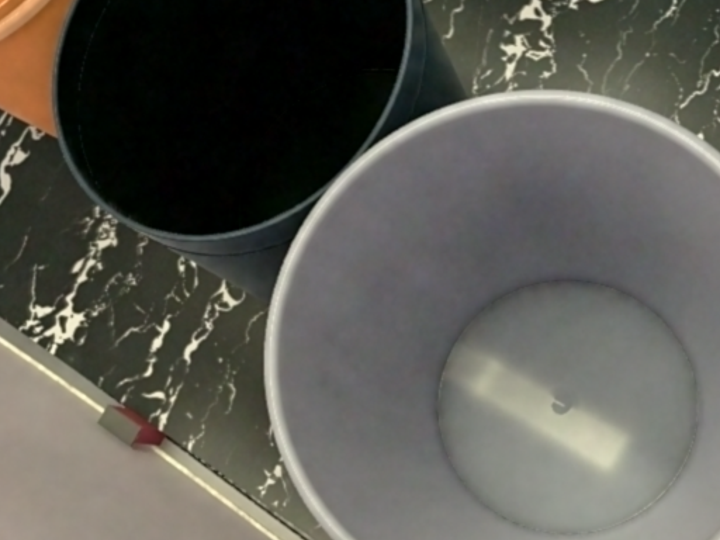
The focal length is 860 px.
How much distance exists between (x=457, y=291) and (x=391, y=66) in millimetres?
219

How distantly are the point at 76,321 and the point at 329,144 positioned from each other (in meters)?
0.286

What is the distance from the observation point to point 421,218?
0.502 metres

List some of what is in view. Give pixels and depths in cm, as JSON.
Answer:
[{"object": "small block", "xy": [118, 421], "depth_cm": 71.9}, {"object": "grey bucket", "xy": [553, 388], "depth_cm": 63.6}]

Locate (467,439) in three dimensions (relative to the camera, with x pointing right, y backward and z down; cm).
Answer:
(8.3, -64.7, 13.1)

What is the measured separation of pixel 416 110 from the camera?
1.547 feet

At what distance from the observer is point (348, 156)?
72.5cm

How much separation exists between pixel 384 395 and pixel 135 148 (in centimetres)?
24.1

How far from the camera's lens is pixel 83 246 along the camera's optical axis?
31.73 inches

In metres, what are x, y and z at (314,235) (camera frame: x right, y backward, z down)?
(-0.023, -0.434, -0.017)

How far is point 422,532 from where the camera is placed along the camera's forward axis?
464 millimetres

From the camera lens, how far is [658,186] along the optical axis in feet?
1.443

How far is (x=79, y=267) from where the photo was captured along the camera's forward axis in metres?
0.802

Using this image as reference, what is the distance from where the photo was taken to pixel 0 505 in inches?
18.22
